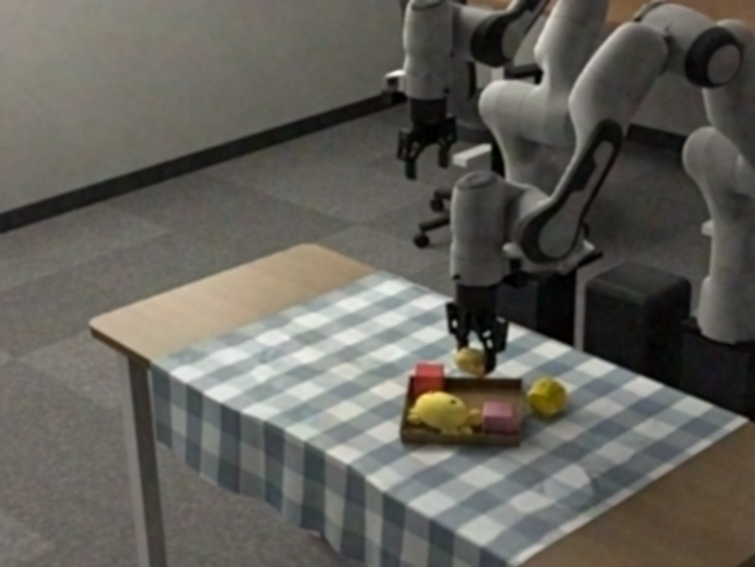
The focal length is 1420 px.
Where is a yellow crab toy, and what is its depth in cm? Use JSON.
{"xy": [440, 414], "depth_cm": 238.5}
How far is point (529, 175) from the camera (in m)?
2.927
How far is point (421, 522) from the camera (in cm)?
219.5
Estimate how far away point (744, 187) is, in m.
2.571
